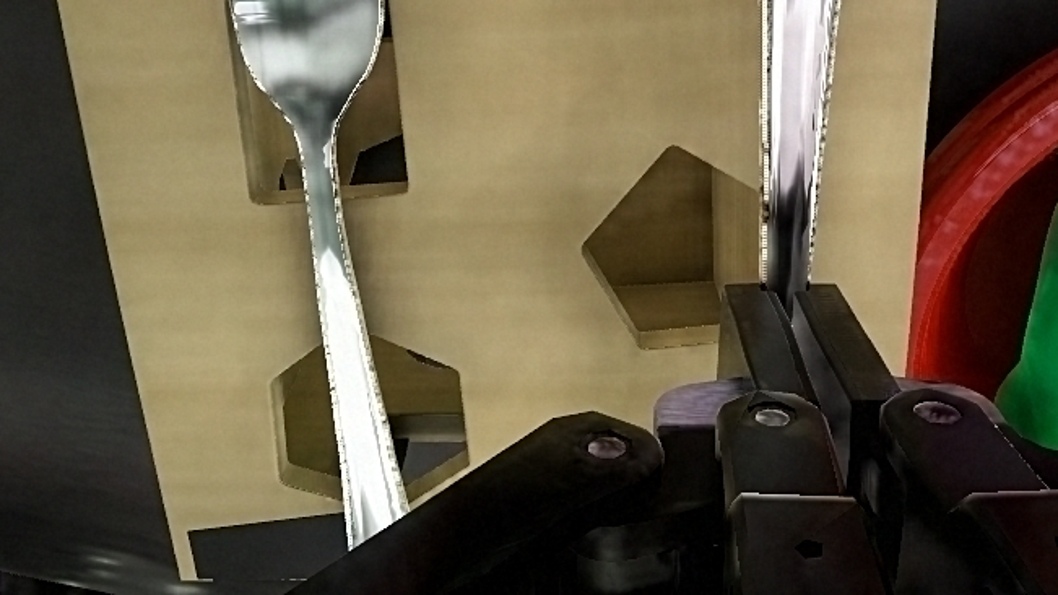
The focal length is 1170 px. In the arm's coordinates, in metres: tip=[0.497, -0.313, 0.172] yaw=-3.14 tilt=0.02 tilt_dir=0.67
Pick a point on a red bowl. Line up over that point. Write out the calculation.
Red bowl: pixel (1037, 72)
Where the gripper would land: (677, 69)
Gap right in the picture ≈ 0.085 m
Gap up in the picture ≈ 0.010 m
Picture right, in the arm's axes = (cos(yaw), sin(yaw)) = (cos(-3.14), sin(-3.14)) = (-1.000, -0.002)
Picture up, in the arm's axes = (-sin(yaw), cos(yaw)) = (0.002, -1.000)
Move = gap right × picture right + gap up × picture up = 0.085 × (-1.000, -0.002) + 0.010 × (0.002, -1.000) = (-0.085, -0.010) m
Goal = tip + move = (0.497, -0.313) + (-0.085, -0.010) = (0.412, -0.323) m
Distance to move = √((-0.085)² + (-0.010)²) = 0.086 m
Lined up already (within 0.02 m)? 0.086 ≥ 0.02, so no
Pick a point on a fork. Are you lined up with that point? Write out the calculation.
Fork: pixel (312, 30)
Where the gripper would land: (677, 69)
Gap right in the picture ≈ -0.072 m
Gap up in the picture ≈ 0.038 m
Picture right, in the arm's axes = (cos(yaw), sin(yaw)) = (cos(-3.14), sin(-3.14)) = (-1.000, -0.002)
Picture up, in the arm's axes = (-sin(yaw), cos(yaw)) = (0.002, -1.000)
Move = gap right × picture right + gap up × picture up = -0.072 × (-1.000, -0.002) + 0.038 × (0.002, -1.000) = (0.072, -0.038) m
Goal = tip + move = (0.497, -0.313) + (0.072, -0.038) = (0.569, -0.351) m
Distance to move = √(0.072² + (-0.038)²) = 0.081 m
Lined up (within 0.02 m)? 0.081 ≥ 0.02, so no
